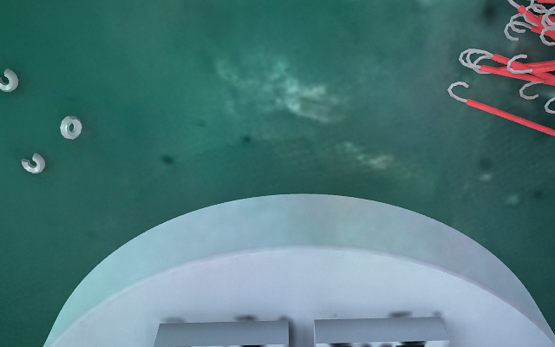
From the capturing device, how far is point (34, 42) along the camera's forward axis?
0.134 meters

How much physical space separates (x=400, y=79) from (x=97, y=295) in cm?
8.6

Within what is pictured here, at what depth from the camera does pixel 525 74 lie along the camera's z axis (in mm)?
132

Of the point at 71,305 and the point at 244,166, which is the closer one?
the point at 71,305

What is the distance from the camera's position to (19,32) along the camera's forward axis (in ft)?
0.437

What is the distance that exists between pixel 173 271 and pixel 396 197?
0.085 meters

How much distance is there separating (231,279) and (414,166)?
8.0 cm

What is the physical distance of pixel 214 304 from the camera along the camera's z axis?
0.277ft

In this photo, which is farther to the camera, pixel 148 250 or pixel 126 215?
pixel 126 215

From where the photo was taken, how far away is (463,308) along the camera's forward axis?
0.278 feet

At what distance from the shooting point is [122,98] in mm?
141

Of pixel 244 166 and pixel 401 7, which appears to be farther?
pixel 244 166

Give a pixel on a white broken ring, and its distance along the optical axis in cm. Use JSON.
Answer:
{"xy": [39, 166], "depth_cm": 14.9}

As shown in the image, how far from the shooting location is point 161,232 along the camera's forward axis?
0.304ft

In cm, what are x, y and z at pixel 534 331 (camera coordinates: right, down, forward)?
(4.0, 2.5, 8.7)

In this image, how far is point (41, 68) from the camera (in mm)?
138

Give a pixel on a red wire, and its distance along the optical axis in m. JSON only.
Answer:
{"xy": [495, 111], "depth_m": 0.136}

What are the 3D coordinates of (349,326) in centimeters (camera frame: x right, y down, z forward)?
(1.1, 2.3, 8.4)

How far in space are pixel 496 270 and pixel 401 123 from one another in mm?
57
